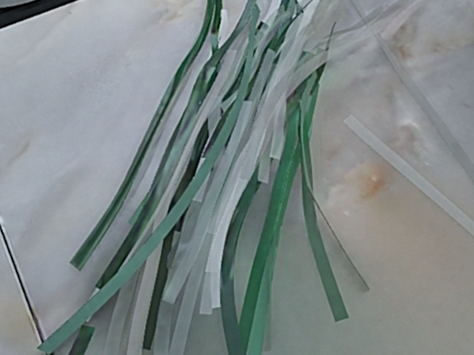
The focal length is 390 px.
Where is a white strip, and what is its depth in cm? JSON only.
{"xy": [205, 214], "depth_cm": 29.9}
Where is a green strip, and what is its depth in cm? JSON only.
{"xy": [65, 327], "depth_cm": 24.4}
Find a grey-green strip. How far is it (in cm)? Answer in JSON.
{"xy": [269, 37], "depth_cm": 40.4}
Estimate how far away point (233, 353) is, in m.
0.246
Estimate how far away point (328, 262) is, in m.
0.282
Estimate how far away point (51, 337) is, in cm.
24.0
